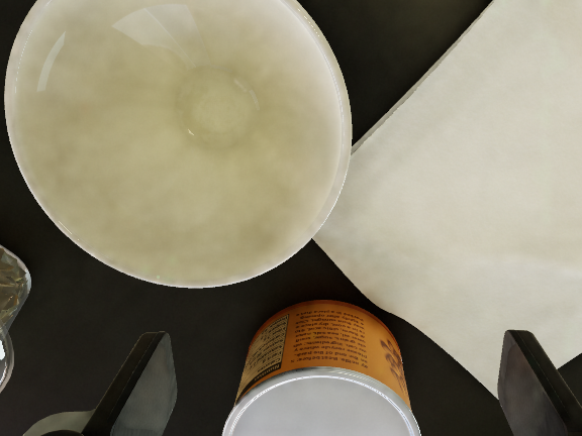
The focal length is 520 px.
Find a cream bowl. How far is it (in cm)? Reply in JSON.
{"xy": [232, 177], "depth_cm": 22.5}
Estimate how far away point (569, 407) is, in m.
0.103
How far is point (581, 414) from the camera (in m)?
0.101
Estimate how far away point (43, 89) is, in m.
0.180
